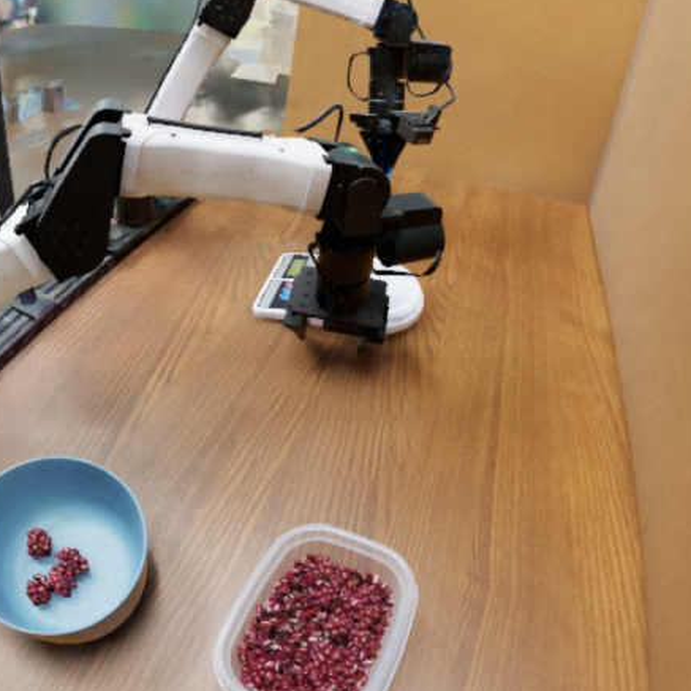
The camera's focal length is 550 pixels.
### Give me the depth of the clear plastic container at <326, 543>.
42.6 cm

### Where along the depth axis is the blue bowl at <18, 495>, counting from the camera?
43.7 cm

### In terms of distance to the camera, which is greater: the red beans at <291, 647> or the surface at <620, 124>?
the surface at <620, 124>

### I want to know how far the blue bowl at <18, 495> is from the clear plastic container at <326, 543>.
28.2 cm

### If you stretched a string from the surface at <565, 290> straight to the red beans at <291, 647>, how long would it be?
69.8 cm

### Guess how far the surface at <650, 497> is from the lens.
50.1 cm

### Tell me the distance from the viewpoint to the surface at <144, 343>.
67.1 cm

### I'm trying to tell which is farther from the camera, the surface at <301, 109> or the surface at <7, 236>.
the surface at <301, 109>

